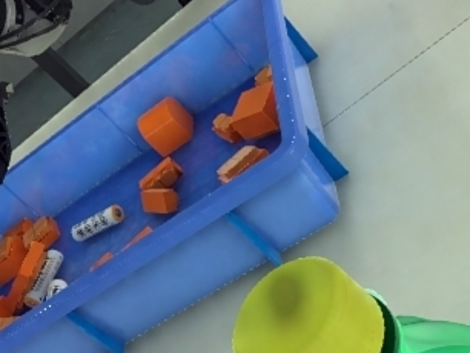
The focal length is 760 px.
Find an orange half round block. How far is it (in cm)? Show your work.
Location: (172, 118)
Endpoints: (153, 107), (181, 145)
Size in the image = √((181 − 153)² + (145 − 107)²) = 47 px
Physical size ≈ 3.9 cm
Depth = focal length × physical size / size in the image = 760 × 3.9 / 47 = 63.1 cm
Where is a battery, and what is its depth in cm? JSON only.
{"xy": [83, 234], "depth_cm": 62.3}
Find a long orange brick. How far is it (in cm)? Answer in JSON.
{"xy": [14, 298], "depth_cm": 60.9}
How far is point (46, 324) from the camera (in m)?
0.463
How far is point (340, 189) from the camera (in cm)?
45.6
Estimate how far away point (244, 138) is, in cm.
55.2
